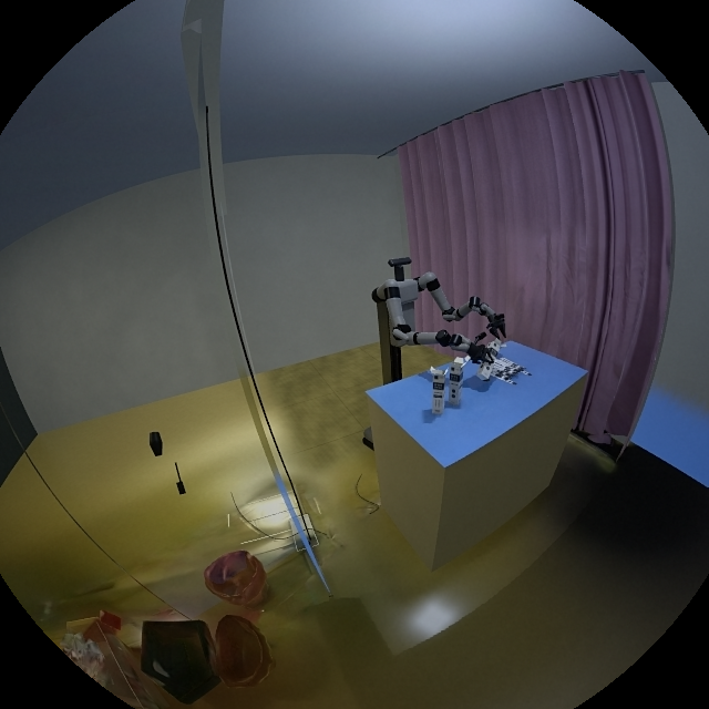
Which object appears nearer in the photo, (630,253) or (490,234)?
(630,253)

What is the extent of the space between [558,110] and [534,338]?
6.431 feet

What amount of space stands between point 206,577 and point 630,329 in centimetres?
296.2

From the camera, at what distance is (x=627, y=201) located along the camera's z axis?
1054 mm

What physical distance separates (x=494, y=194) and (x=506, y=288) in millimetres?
893

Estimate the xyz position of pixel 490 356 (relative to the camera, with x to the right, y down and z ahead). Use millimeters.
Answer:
(617, 8, 1208)

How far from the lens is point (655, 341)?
3.847ft

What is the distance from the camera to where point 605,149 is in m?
1.02

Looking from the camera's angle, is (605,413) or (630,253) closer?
(630,253)

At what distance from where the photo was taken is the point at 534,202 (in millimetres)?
1760

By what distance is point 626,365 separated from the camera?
1.35 m

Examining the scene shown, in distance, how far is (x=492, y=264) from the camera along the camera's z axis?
7.940 ft

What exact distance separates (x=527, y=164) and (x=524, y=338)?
60.04 inches

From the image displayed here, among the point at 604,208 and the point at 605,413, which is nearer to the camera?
the point at 604,208

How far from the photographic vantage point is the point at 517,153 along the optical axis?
1704 millimetres

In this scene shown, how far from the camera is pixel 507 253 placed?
2199 mm

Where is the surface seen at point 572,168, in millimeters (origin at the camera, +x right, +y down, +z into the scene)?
(1591, -1356, 1356)
